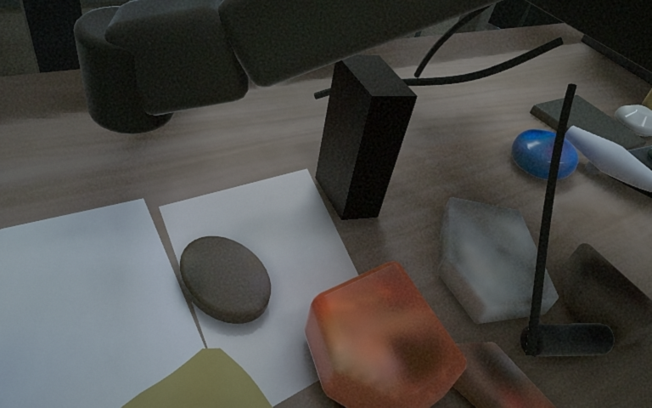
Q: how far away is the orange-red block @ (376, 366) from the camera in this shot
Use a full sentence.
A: The camera is separated from the orange-red block @ (376, 366) by 281 millimeters.
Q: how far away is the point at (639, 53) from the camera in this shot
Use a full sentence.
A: The camera is separated from the point at (639, 53) by 405 millimeters.
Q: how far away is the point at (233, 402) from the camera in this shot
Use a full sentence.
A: The camera is separated from the point at (233, 402) by 301 millimeters.
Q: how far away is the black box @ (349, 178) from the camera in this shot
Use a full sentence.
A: The camera is separated from the black box @ (349, 178) by 396 millimeters.
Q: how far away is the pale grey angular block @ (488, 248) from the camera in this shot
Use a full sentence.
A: The camera is separated from the pale grey angular block @ (488, 248) by 402 millimeters.
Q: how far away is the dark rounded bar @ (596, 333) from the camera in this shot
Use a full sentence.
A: The camera is separated from the dark rounded bar @ (596, 333) by 360 millimeters.
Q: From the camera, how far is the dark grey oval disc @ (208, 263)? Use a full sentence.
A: The z-distance from the camera to the dark grey oval disc @ (208, 263) is 356 millimeters.
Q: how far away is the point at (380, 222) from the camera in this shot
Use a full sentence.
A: The point at (380, 222) appears at a camera distance of 437 millimeters.
